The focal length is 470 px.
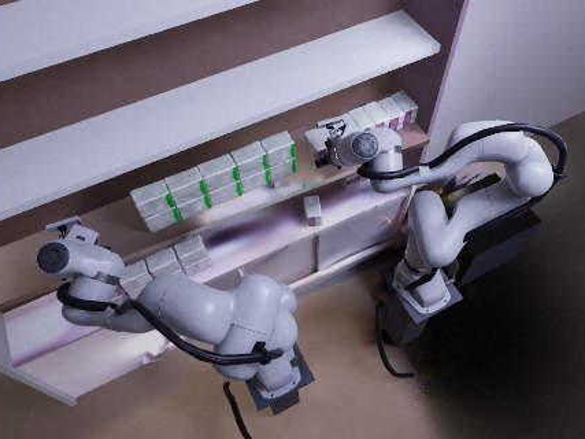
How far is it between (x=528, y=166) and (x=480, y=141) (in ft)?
0.444

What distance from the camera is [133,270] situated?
1.631 metres

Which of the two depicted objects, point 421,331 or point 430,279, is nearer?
point 430,279

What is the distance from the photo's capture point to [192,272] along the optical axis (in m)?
1.757

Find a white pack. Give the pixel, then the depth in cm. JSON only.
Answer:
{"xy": [188, 251], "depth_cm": 166.1}

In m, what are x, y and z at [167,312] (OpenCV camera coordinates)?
(-0.246, 0.182, 0.935)

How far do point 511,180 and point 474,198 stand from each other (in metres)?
0.138

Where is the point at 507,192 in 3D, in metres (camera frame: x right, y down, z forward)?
(0.603, -0.075, 1.294)

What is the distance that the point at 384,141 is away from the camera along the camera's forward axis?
1.270m

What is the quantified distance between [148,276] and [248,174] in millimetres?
518

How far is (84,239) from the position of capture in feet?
3.908

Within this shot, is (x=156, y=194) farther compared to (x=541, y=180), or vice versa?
(x=156, y=194)

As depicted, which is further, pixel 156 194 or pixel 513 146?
pixel 156 194

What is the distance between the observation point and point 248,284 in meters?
0.970

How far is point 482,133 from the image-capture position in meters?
1.158

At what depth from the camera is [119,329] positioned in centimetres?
102.2

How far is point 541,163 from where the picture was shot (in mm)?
1185

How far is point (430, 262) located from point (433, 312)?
1.125 feet
